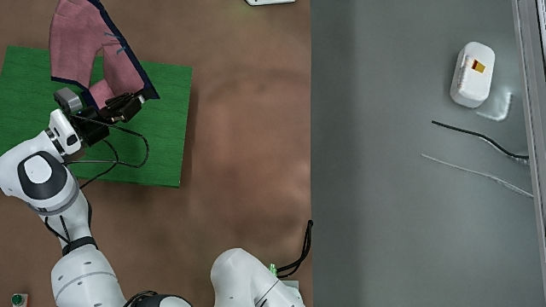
The straight-line distance between the point at (7, 149) and the white rounded box @ (468, 69) is 1.95 meters.
The vector from the jogging trousers @ (74, 45) to the point at (224, 73) has a length of 0.50 meters.
The real-world distance between the point at (342, 286) and the point at (35, 228) is approximately 1.24 meters.
The range from the camera to the jogging trousers @ (74, 45) is 1.60 meters.
The depth of the point at (39, 124) is 1.76 meters.
The depth of the white rounded box @ (468, 69) exceeds that of the point at (224, 73) by 0.88 meters.
The 3D distance between the point at (354, 59) and the point at (39, 124) comes to 1.54 meters.
